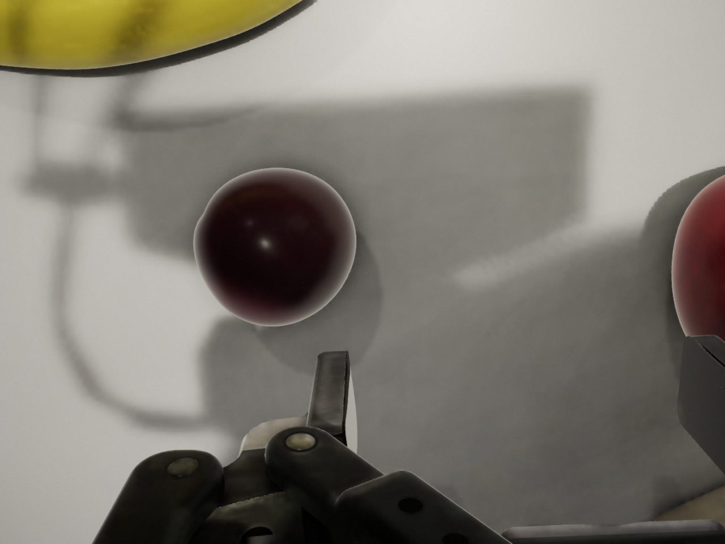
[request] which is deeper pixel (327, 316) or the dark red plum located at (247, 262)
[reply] Pixel (327, 316).
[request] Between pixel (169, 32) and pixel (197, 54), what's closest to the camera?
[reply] Pixel (169, 32).
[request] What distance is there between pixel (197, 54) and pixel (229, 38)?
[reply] 1.2 cm.
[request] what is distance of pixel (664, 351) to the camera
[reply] 26.9 cm.
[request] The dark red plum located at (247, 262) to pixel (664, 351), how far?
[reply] 16.3 cm.
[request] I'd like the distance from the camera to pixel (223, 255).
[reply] 21.0 cm.
